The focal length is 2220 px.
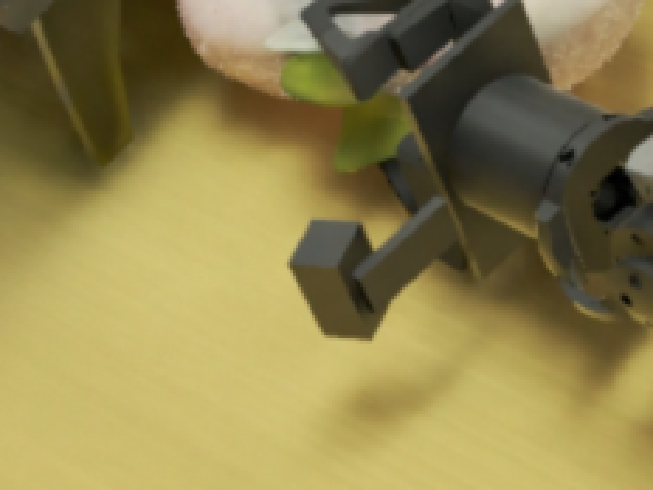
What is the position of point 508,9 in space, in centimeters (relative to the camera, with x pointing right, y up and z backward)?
(7.1, 9.2, -87.0)

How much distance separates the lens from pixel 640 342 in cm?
90.2

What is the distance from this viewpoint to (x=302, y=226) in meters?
0.989

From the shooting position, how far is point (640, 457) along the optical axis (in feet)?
2.842

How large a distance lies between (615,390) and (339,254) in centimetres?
13.1

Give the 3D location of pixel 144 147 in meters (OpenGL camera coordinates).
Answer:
(-0.086, 0.046, -1.047)

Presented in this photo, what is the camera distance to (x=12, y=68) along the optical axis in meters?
1.107

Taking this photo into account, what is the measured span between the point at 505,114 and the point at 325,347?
142mm

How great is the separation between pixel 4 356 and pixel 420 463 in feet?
0.677

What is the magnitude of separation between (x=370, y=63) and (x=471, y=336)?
0.129 meters

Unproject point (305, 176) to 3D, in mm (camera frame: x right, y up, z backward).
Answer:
(-10, 31, -1009)

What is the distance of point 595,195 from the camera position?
84.0cm

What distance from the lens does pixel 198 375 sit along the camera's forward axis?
3.110 ft

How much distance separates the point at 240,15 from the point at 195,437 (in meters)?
0.190

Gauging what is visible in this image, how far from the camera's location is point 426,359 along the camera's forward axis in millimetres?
924

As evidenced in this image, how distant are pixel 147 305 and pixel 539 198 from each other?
217mm

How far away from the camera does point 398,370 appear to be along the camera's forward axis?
0.924 m

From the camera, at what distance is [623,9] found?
92.7 centimetres
